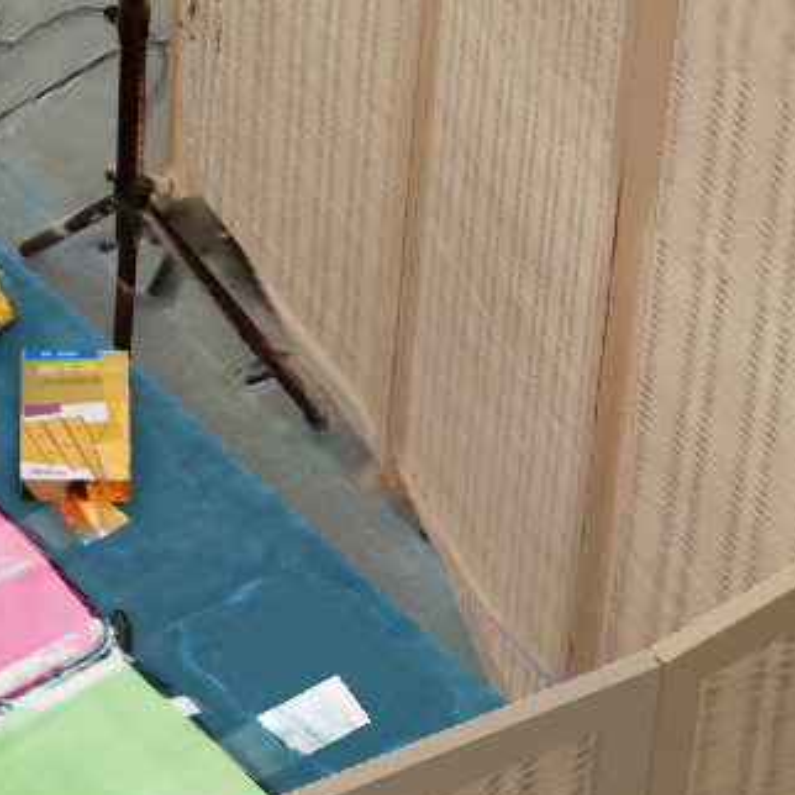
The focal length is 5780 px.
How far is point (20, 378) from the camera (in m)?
4.744
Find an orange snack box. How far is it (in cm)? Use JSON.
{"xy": [85, 411], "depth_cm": 471.8}
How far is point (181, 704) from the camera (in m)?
4.522
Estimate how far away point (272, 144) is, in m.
5.736
